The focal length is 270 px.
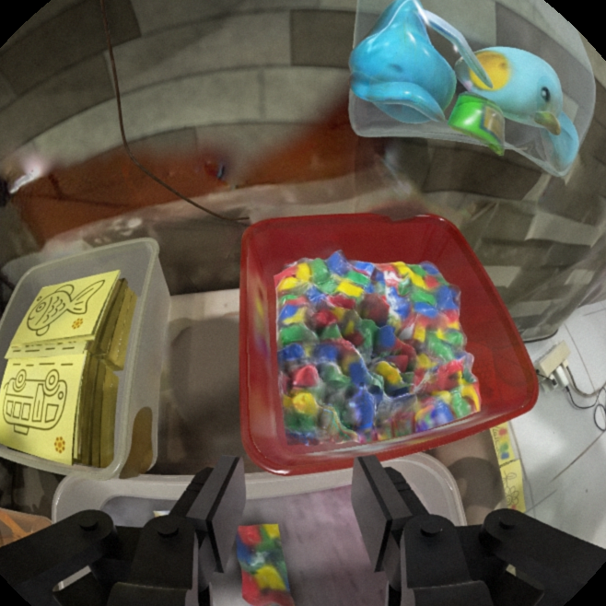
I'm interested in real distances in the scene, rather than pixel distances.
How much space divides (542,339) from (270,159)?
0.772 metres

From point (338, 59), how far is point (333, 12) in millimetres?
39

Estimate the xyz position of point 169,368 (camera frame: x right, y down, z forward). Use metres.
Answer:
(-0.115, 0.056, 0.212)

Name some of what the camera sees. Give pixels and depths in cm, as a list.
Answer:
- clear card tub [140,425]: 14.2 cm
- coloured packet [349,281]: 23.2 cm

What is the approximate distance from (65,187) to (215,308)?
202 mm

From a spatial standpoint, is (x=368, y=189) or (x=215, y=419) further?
(x=368, y=189)

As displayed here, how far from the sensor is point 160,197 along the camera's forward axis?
0.209 meters

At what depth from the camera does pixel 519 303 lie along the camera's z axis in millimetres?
411

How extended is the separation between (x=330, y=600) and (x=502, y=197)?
15.14 inches

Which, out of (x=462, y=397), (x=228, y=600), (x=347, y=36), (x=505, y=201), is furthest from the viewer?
(x=505, y=201)

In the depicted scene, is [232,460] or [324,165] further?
[324,165]

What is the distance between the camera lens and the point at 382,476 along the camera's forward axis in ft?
0.218

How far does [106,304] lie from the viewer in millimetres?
198

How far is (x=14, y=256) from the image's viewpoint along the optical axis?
18.2 centimetres

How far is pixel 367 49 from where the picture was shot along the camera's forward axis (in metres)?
0.091

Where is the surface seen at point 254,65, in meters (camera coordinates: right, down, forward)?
(-0.035, -0.180, 0.150)

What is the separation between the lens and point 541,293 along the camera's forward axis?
0.400 metres

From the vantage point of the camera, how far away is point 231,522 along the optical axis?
0.060 m
